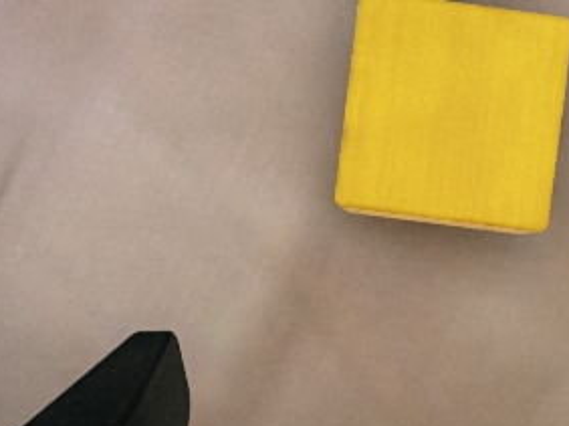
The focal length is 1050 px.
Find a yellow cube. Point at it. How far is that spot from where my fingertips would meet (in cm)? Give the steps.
Where the fingertips would meet: at (432, 381), depth ≈ 11.3 cm
Yellow cube: at (432, 146), depth ≈ 14.6 cm
Ahead = object depth - fingertip depth = 14.6 - 11.3 = 3.3 cm
Right of the fingertips ≈ 0.0 cm
Down from the fingertips ≈ -3.0 cm
Total distance = sqrt(ahead^2 + right^2 + down^2) = sqrt(3.3^2 + 0.0^2 + (-3.0)^2) = 4.5 cm
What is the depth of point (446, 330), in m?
0.176
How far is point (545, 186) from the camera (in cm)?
14.7
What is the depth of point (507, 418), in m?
0.177
